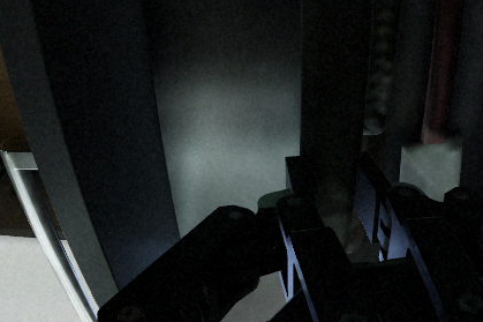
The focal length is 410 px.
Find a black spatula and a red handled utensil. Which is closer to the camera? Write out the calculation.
Black spatula: pixel (327, 27), depth ≈ 12.8 cm
Red handled utensil: pixel (422, 165), depth ≈ 29.3 cm
Compare the depths: 12.8 < 29.3
Closer to the camera: black spatula
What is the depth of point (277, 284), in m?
0.383
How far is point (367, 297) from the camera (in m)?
0.076
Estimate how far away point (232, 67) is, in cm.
26.8
